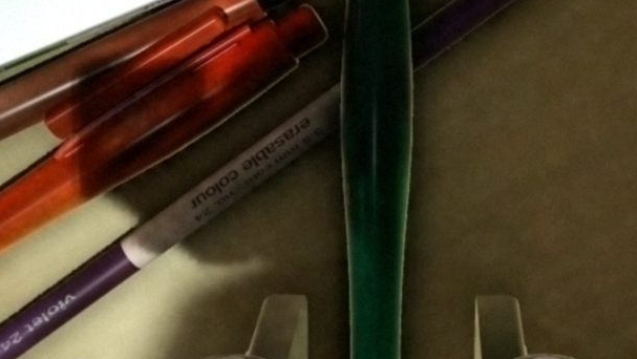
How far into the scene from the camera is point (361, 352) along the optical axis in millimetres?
217

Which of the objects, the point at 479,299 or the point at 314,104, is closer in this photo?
the point at 479,299

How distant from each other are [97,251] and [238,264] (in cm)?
2.8

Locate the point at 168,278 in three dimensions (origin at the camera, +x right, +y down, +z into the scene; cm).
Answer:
(-3.0, 2.0, 23.0)

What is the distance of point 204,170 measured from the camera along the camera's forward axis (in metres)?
0.226

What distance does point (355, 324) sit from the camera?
21.7 centimetres

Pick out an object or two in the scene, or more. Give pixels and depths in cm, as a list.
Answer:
- violet pencil [300,134]: 21.7 cm
- green pen [388,29]: 20.1 cm

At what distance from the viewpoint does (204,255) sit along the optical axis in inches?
9.02

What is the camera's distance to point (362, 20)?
0.202 meters

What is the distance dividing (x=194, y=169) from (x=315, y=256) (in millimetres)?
29

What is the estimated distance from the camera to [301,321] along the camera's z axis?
0.186 meters

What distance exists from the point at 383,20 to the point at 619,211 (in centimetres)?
6.3

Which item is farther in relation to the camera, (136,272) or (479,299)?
(136,272)

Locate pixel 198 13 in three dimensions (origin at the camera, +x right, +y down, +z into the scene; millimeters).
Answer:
(-22, -31, 212)

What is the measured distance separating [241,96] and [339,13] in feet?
0.084

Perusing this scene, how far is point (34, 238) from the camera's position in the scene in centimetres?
23.0

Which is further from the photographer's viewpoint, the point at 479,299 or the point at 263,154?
the point at 263,154

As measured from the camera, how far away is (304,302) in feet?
0.636
